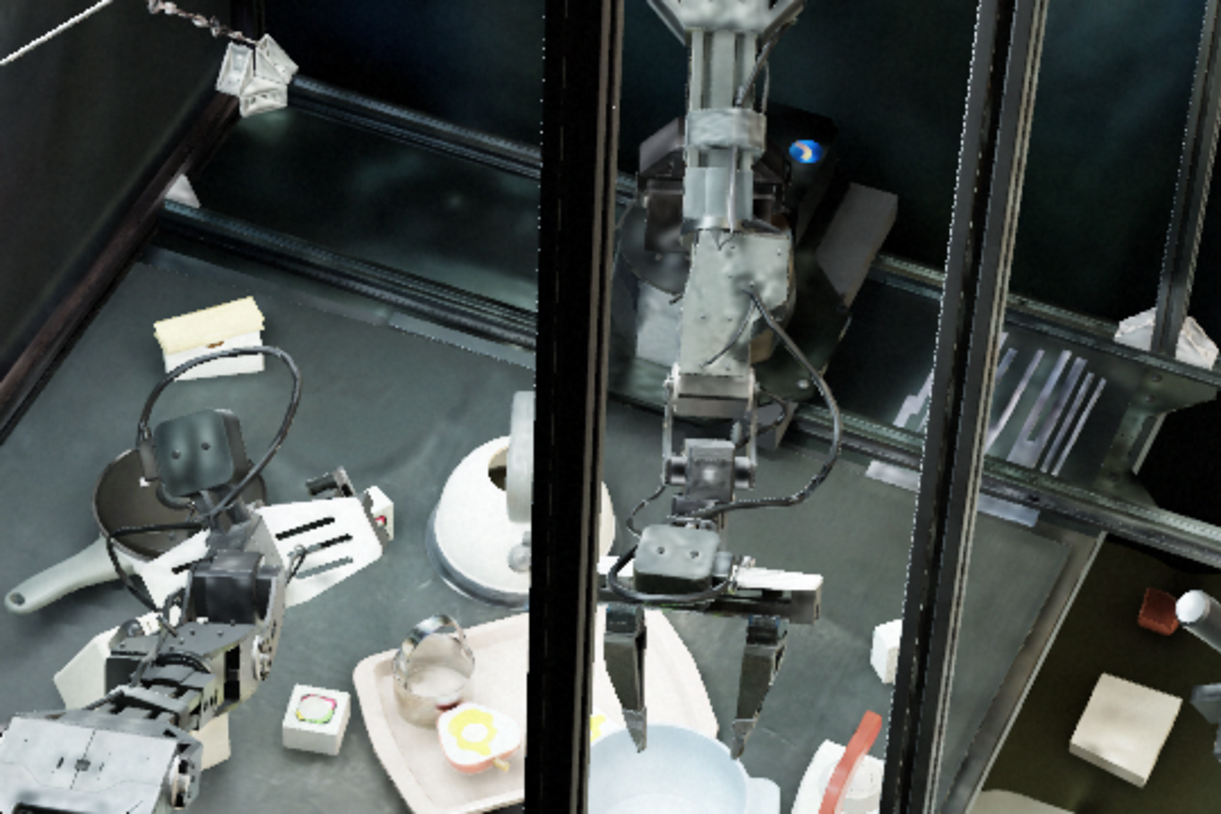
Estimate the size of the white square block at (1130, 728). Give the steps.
Physical span ≈ 6.5 cm
Opposite edges: (1085, 707), (1162, 743)
Apparent span = sqrt((1162 - 1085)^2 + (743 - 707)^2) = 85 px
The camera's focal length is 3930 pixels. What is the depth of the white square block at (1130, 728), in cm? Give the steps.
Depth = focal length * physical span / apparent span = 3930 * 6.5 / 85 = 300.5 cm
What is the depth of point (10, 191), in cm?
274.5
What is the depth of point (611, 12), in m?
1.250
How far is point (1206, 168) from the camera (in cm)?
276.6
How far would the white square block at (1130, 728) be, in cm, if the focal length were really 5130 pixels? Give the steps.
Depth = focal length * physical span / apparent span = 5130 * 6.5 / 85 = 392.3 cm
